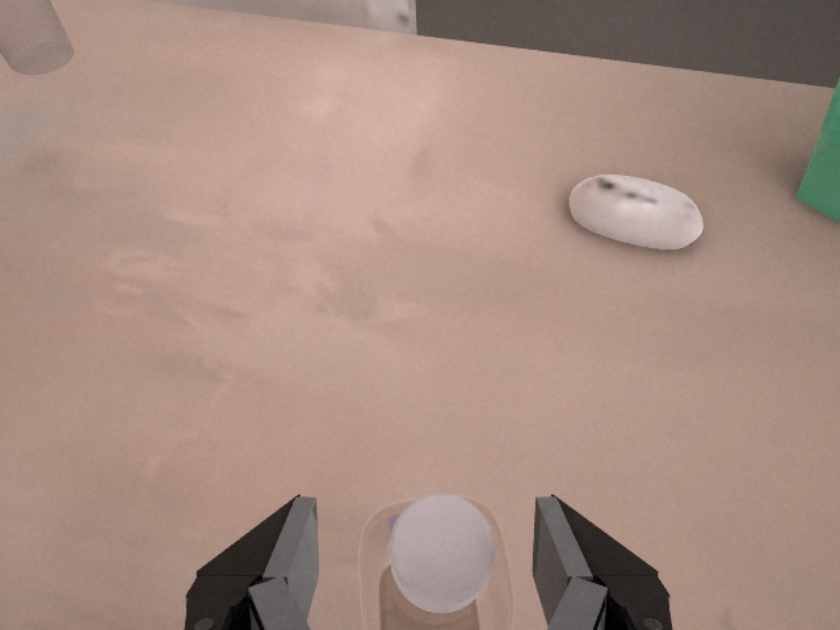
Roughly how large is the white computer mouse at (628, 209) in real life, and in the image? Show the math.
True span ≈ 12.0 cm
Endpoints: (570, 194), (703, 228)
Span in pixels = √((703 - 570)² + (228 - 194)²) = 137 px
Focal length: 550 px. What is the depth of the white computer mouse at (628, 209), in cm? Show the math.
Depth = focal length · true span / span in pixels = 550 · 12.0 / 137 = 48.2 cm
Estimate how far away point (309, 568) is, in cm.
15.6
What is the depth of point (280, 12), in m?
0.864
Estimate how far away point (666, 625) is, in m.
0.116
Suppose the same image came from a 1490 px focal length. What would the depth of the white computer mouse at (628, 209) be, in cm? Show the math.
Depth = focal length · true span / span in pixels = 1490 · 12.0 / 137 = 130.5 cm
